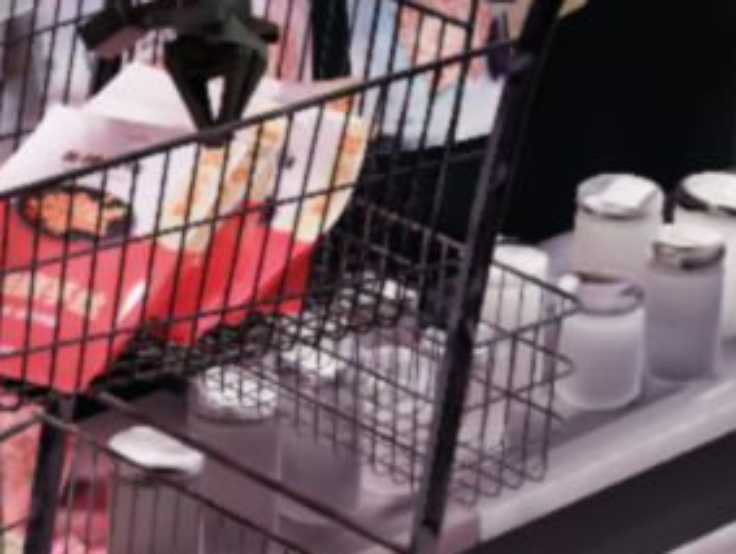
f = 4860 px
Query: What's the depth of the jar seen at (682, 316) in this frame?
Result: Maybe 4.93 m.
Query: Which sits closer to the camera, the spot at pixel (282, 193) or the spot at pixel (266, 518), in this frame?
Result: The spot at pixel (282, 193) is nearer the lens.
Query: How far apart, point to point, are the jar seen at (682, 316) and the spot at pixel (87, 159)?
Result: About 1.34 m, straight-line.
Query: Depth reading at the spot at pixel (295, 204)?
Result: It's 3.77 m away.
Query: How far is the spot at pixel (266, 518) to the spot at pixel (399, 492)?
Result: 0.20 m
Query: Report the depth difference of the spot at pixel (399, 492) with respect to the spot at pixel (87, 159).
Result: by 0.99 m
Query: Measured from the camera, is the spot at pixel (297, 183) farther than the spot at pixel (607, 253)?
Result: No
